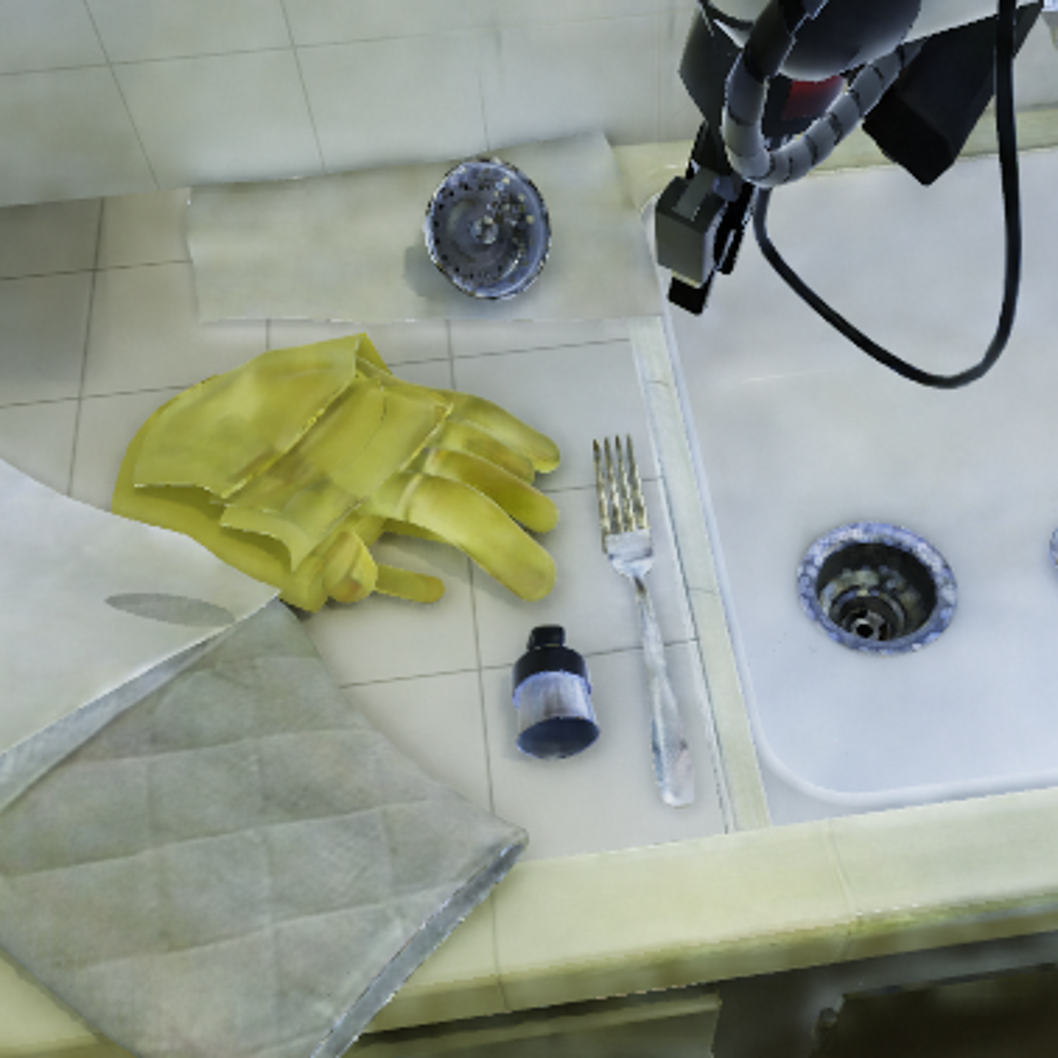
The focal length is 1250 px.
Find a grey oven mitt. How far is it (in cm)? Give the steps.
Location: (244, 950)
Edges: (44, 985), (332, 674)
Apparent size = √((332 − 44)² + (985 − 674)²) = 424 px
Real size ≈ 18.4 cm
Distance = focal length × real size / apparent size = 1250 × 18.4 / 424 = 54.2 cm
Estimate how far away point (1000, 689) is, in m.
0.841
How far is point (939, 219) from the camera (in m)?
0.906
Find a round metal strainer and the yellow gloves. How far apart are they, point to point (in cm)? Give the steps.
Round metal strainer: at (474, 233), depth ≈ 75.6 cm
Yellow gloves: at (334, 477), depth ≈ 64.6 cm
Gap in the image plane ≈ 17.2 cm
Depth gap = 75.6 − 64.6 = 11.0 cm
Distance = √(gap in the image plane² + depth gap²) = √(17.2² + 11.0²) = 20.4 cm
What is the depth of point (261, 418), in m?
0.657
